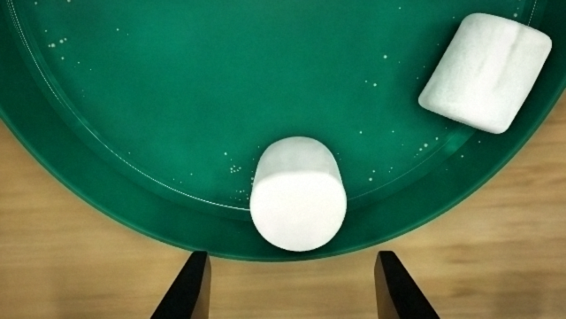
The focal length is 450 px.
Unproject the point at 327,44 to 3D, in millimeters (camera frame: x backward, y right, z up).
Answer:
(-145, 14, 37)

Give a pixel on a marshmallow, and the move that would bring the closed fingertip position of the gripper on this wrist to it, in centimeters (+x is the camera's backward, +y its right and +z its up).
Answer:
(291, 170), offset (-0.4, 0.0, 2.6)

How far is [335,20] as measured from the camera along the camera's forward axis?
0.143 m

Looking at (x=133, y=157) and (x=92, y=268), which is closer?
(x=133, y=157)

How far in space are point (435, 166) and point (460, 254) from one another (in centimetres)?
4.3

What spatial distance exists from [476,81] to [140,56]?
103 mm

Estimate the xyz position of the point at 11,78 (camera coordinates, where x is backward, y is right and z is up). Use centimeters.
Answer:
(-14.2, -8.5, 2.5)

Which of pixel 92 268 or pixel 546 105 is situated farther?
pixel 92 268

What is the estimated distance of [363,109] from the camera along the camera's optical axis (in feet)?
0.503

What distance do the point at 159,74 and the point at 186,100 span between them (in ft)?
0.039

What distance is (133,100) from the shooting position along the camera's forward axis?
15.3 centimetres

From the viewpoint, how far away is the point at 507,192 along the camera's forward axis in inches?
6.65

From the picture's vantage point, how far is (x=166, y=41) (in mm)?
146

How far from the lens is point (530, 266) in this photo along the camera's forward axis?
0.179 m

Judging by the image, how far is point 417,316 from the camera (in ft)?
0.347

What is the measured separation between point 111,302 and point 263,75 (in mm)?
114

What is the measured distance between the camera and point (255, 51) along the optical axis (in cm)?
14.6

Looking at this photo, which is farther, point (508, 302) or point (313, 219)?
point (508, 302)
